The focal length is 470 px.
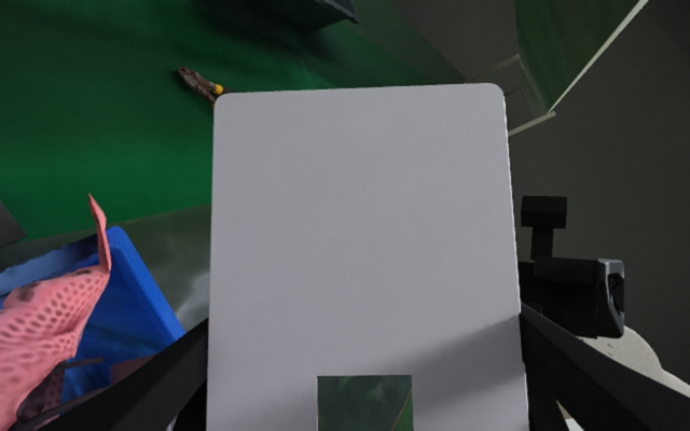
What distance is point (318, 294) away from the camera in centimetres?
10.2

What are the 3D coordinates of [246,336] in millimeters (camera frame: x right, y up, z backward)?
(-21, -26, -101)

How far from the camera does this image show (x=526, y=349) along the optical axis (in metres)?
0.095

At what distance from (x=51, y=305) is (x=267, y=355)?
0.136m

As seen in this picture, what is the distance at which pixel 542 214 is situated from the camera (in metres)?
0.469

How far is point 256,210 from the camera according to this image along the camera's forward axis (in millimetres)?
105

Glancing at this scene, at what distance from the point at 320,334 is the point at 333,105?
0.052m

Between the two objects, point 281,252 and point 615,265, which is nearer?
point 281,252

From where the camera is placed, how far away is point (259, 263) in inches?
4.07

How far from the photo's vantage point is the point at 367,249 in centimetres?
10.3

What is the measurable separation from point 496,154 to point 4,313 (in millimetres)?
184

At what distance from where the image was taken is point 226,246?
0.342 ft

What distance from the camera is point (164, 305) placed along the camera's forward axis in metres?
0.272

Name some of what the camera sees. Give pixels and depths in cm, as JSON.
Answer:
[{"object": "white plastic casing", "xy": [340, 231], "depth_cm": 10.4}, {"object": "pink mesh fabric", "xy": [31, 313], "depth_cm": 18.3}]

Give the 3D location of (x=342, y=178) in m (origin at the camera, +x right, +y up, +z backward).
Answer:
(-0.001, 0.008, -0.105)

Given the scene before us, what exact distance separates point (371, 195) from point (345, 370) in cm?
3.8

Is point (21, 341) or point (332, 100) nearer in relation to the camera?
point (332, 100)

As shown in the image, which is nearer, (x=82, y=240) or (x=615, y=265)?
(x=82, y=240)
